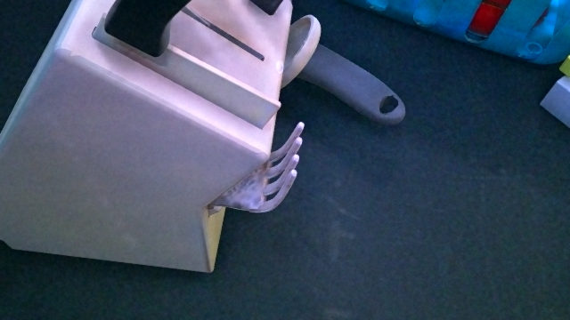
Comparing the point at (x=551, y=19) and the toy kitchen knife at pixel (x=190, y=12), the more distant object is the point at (x=551, y=19).
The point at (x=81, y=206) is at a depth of 19.2 cm.
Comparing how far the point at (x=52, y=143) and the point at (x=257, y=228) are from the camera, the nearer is the point at (x=52, y=143).
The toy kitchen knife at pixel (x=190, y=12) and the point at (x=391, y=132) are 16.5 cm apart.
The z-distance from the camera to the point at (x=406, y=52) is 32.9 cm.
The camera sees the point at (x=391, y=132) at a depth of 29.4 cm.
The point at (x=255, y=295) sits 23.7 cm from the camera.
